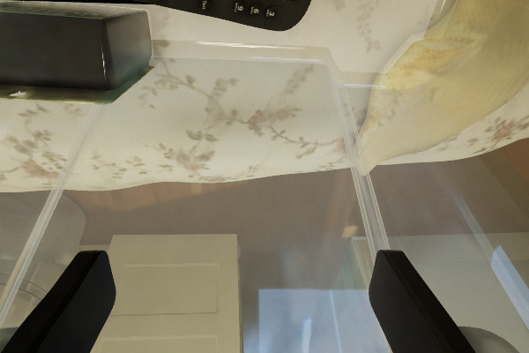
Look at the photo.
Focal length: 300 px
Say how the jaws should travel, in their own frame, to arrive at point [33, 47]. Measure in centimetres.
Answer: left 12, up 7, forward 9
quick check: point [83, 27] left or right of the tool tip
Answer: left
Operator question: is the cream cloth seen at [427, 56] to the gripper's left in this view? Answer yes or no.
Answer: no
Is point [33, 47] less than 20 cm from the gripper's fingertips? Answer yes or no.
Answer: yes
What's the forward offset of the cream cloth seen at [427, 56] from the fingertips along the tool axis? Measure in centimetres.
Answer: 16
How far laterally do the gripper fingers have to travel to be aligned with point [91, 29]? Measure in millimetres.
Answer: left 83
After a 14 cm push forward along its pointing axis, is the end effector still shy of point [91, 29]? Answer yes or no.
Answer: no
